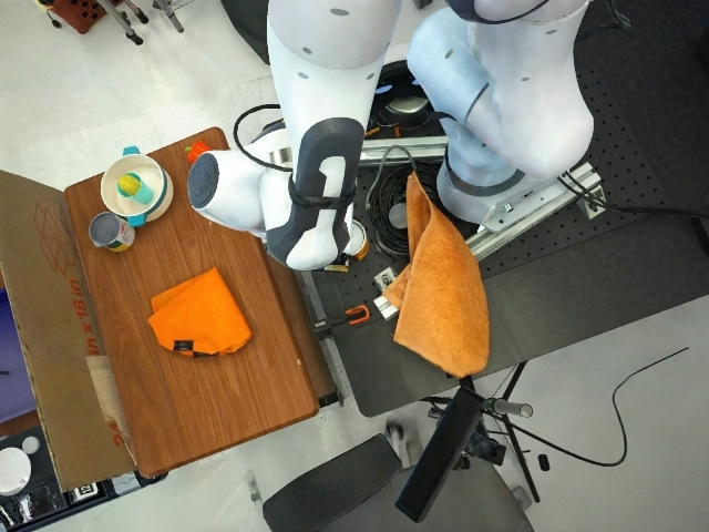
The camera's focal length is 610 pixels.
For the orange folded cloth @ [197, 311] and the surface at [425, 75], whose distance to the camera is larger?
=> orange folded cloth @ [197, 311]
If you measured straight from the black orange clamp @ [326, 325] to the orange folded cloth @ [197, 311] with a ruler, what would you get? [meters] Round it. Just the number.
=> 0.25
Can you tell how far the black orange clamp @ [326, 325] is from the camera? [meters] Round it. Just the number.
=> 1.08
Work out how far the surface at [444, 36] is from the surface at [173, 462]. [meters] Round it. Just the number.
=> 0.85
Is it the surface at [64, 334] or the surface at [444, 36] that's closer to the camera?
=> surface at [444, 36]
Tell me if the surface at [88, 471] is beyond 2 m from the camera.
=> no
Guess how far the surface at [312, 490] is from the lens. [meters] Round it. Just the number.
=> 1.04
